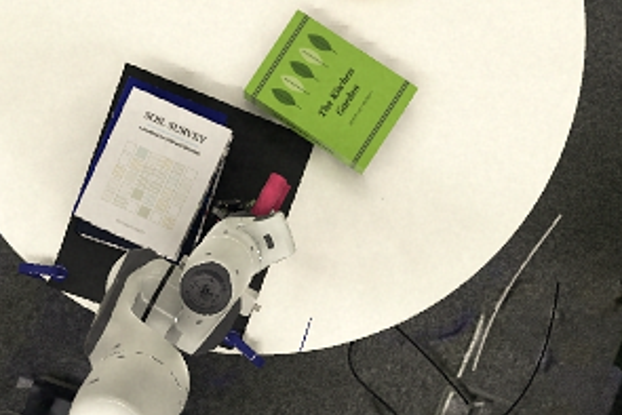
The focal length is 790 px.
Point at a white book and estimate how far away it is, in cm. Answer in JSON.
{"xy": [144, 209], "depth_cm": 130.7}
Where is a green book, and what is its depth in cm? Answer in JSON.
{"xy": [332, 106], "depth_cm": 139.3}
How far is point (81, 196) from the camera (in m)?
1.344
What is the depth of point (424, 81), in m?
1.444
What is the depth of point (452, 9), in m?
1.450
